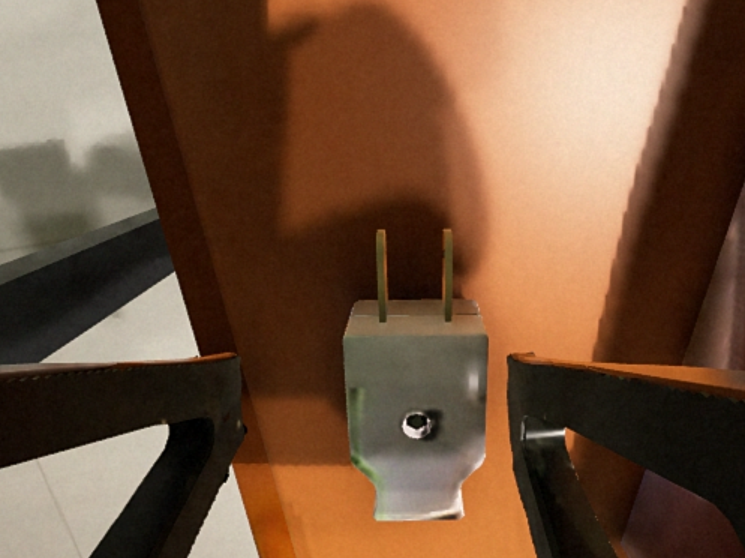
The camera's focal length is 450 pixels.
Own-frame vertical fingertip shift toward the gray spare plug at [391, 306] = up
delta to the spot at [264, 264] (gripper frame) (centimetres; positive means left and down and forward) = (2.5, -2.1, 1.4)
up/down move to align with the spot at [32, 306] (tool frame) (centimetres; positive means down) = 2.6
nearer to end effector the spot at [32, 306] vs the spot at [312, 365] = spot at [312, 365]
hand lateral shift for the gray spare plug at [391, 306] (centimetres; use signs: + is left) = -0.3
